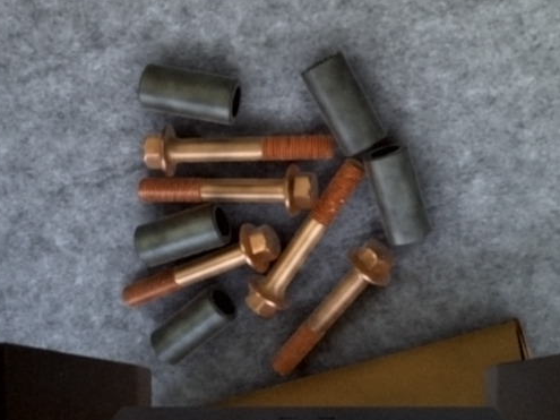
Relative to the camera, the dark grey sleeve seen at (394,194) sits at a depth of twenty-eight centimetres.
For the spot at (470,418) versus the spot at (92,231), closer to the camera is the spot at (470,418).
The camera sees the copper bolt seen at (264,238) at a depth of twenty-nine centimetres.
